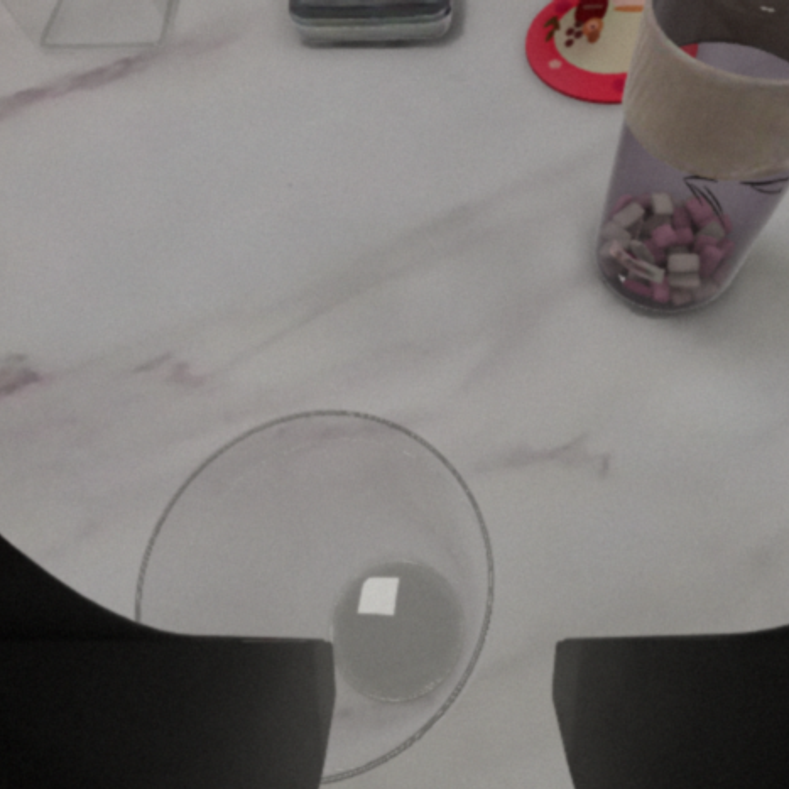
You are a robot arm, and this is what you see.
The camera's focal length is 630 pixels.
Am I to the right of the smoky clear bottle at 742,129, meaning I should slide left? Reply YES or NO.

NO.

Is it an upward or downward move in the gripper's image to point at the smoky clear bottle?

Up.

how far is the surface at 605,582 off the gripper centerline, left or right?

0.080 meters to the right.

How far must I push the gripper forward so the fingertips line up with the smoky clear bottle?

0.162 meters.

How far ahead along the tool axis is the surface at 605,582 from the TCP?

0.160 meters.

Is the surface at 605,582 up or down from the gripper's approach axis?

Down.

